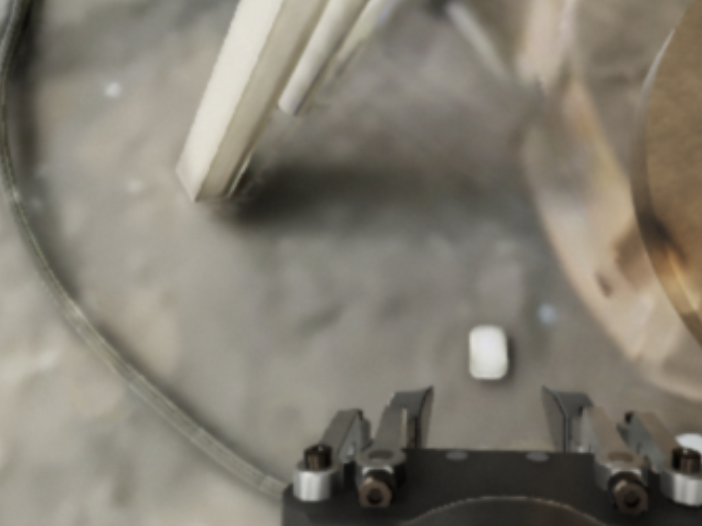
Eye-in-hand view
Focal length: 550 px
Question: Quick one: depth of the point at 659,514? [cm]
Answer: 10.0 cm.

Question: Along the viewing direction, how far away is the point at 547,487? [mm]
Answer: 115 mm.

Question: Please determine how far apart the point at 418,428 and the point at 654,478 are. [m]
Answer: 0.076 m.

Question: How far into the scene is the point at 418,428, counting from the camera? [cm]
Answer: 17.5 cm.

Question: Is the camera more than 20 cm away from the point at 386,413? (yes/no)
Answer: No.

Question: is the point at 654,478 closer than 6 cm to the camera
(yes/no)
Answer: No.

